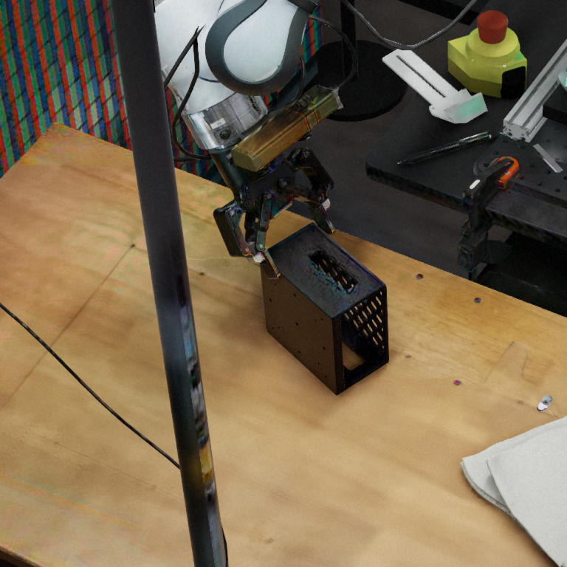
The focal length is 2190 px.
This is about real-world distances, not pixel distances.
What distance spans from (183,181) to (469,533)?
0.658 m

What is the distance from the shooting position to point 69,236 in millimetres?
2730

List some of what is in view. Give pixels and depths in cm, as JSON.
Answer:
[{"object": "pen", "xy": [439, 151], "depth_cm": 281.6}, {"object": "emergency stop button", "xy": [475, 65], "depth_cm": 286.6}, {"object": "black box", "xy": [294, 314], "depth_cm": 250.8}, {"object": "white bracket", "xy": [458, 107], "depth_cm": 283.8}]

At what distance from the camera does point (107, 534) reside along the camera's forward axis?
7.910ft

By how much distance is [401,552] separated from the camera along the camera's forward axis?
2.371 meters

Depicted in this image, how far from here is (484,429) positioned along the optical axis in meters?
2.481

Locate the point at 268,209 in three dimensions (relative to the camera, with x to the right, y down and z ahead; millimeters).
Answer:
(-17, -83, 2465)

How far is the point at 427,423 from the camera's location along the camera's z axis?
8.176 ft

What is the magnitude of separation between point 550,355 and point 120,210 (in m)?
0.582

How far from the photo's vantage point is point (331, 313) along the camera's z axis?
2434 millimetres

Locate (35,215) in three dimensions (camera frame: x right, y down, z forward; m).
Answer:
(-0.313, -0.085, 2.759)

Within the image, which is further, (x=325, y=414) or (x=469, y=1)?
(x=469, y=1)

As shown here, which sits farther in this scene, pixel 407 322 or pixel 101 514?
pixel 407 322

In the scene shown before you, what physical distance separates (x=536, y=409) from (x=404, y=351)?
0.174 metres

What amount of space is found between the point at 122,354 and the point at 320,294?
27.8cm

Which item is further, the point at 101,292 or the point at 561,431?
the point at 101,292

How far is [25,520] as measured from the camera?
7.973ft

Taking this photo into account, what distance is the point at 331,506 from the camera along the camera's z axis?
7.936 ft
